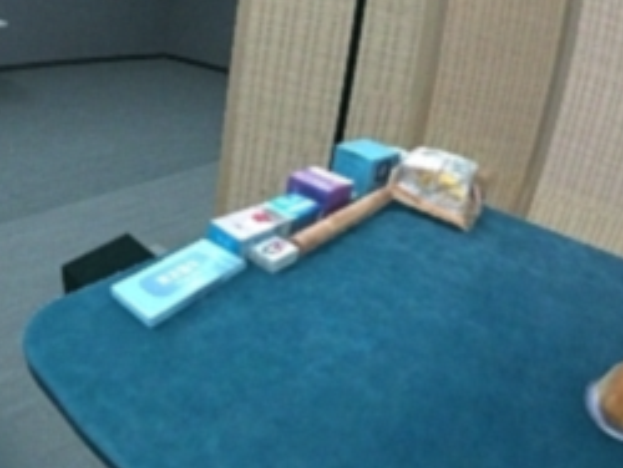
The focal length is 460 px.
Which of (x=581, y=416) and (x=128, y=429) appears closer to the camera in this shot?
(x=128, y=429)

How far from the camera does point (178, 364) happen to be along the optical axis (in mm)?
353

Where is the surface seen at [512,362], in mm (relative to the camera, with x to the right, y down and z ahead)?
(198, 131, 419)

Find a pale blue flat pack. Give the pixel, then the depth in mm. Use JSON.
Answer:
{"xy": [158, 287], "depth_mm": 417}

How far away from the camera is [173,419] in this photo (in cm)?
30.4

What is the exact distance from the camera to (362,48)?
1.207m

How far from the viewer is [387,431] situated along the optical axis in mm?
330

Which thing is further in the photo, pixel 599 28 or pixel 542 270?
pixel 599 28

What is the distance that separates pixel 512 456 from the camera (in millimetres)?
315

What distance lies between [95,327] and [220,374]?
0.117 metres

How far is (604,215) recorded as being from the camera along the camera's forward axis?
1.288m

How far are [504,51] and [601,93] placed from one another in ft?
1.159

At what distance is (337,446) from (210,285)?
20.5 cm

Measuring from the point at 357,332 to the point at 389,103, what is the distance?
0.966 m

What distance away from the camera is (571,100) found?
1264 mm

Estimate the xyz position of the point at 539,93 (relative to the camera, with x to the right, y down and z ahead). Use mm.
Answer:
(731, -416, 1287)

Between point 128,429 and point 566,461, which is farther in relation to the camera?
point 566,461

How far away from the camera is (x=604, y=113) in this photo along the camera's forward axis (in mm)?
1203
